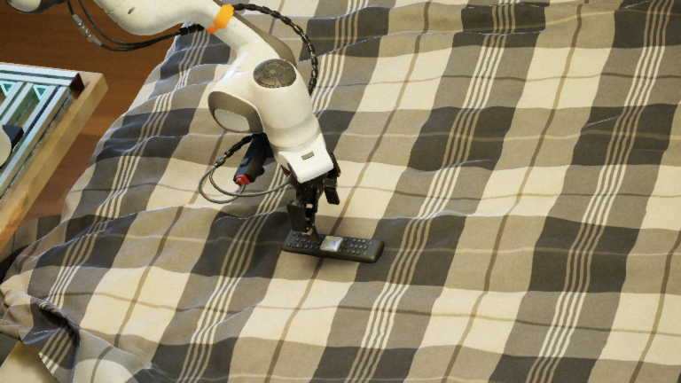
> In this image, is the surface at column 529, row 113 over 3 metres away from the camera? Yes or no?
yes
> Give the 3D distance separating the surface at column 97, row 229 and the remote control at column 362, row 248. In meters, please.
~0.53 metres
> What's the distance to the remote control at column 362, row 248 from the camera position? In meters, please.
~4.47 metres
